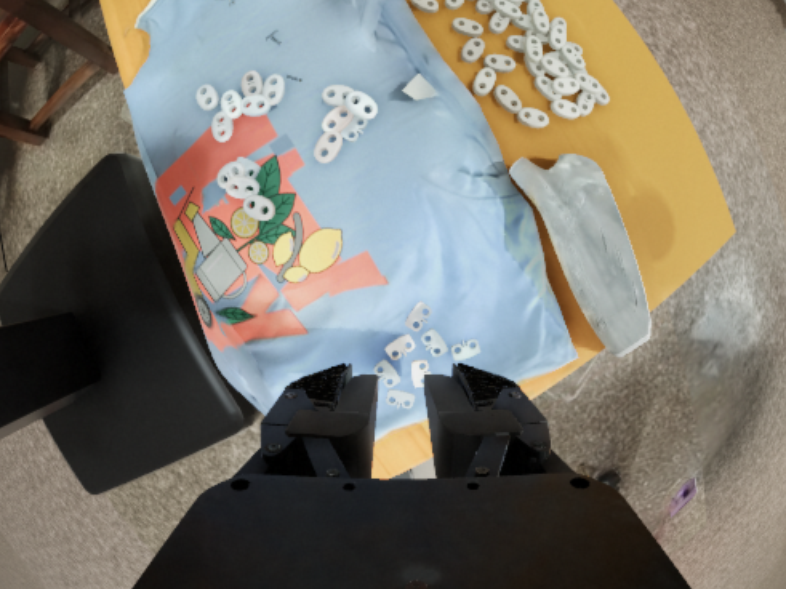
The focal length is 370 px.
- Where does the translucent plastic bag seen at x=623, y=311 sit laterally compared with the fingertips? Roughly is fine.
- right by 14 cm
- Which one, up or down in the camera frame, makes the tool point straight at the translucent plastic bag seen at x=623, y=311?
- up
- Which way should I jog the tool to line it up with the spot at pixel x=136, y=130, left or right?
- left
- Left/right offset of the spot at pixel x=479, y=237 with respect to the end effector? Roughly is fine.
- right by 5 cm
